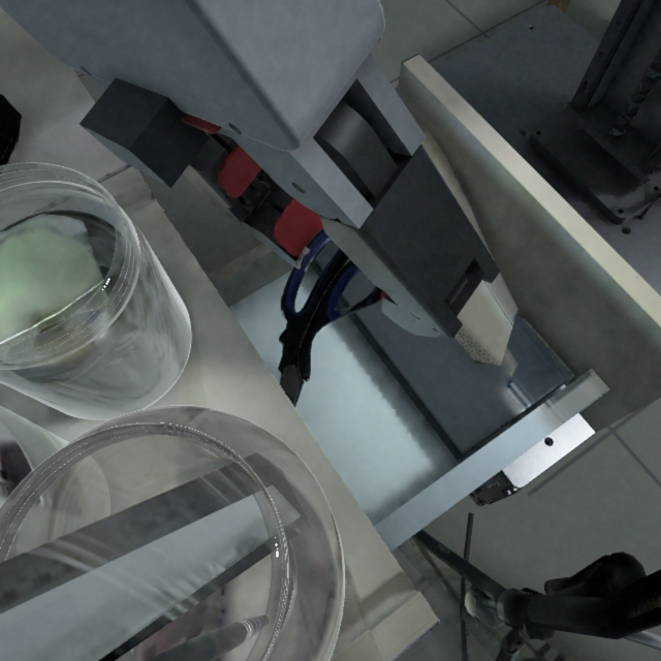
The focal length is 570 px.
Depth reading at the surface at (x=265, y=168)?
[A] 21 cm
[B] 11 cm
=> A
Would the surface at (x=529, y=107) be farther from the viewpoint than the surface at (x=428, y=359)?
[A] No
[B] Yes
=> B
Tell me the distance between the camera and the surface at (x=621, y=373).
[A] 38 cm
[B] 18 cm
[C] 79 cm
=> A
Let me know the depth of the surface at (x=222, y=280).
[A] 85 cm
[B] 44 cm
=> B
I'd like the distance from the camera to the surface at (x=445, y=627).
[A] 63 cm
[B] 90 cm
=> B
